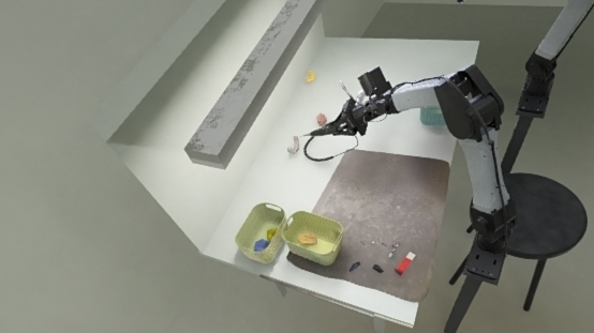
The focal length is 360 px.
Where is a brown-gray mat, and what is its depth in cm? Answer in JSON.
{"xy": [358, 184], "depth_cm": 116.8}
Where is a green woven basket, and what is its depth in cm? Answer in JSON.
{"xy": [246, 240], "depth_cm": 110.4}
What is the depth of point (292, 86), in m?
1.494
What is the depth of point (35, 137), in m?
1.077
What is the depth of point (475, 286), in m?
1.111
